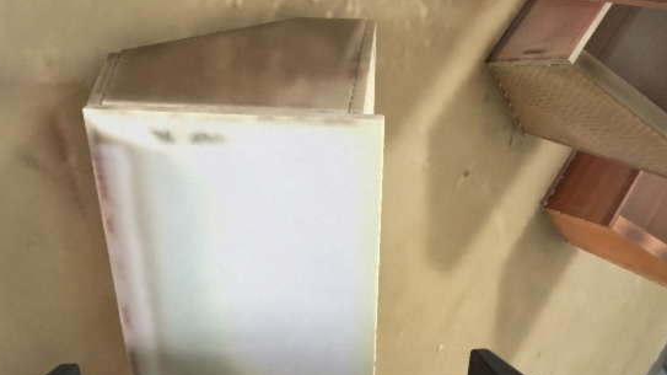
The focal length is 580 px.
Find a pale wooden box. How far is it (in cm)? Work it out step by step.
Pixel: (232, 205)
Endpoints: (108, 253), (379, 253)
Span in the image = 379 - 108 = 271 px
True span ≈ 4.4 cm
Distance from the camera = focal length · true span / span in the image = 580 · 4.4 / 271 = 9.4 cm
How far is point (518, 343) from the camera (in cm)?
27.8
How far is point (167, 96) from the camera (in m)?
0.089
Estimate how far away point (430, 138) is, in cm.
18.8
